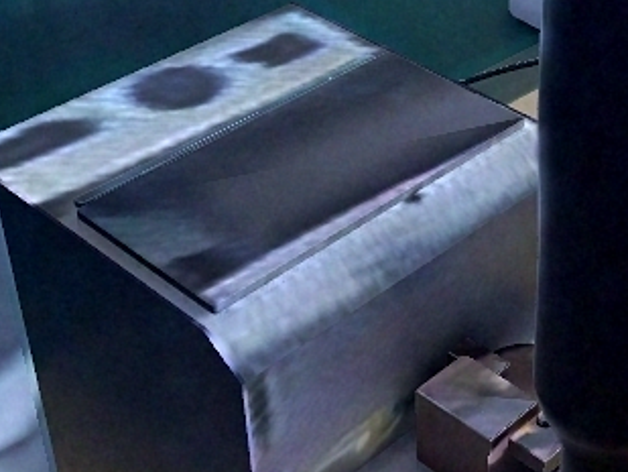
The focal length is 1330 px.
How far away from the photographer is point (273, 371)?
13.51 inches

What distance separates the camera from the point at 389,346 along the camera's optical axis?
1.230 ft

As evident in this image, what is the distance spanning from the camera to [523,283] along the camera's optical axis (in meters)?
0.412

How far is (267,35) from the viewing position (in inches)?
18.01

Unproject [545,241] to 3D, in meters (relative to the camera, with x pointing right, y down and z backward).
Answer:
(0.052, 0.001, -0.298)

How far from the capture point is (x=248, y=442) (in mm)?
349

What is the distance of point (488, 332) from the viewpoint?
0.410m

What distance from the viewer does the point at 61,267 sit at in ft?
1.276

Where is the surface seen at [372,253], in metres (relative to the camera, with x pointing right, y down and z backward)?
(0.016, 0.005, -0.365)

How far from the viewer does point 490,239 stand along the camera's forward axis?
0.388 meters

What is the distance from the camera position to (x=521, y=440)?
0.363 metres
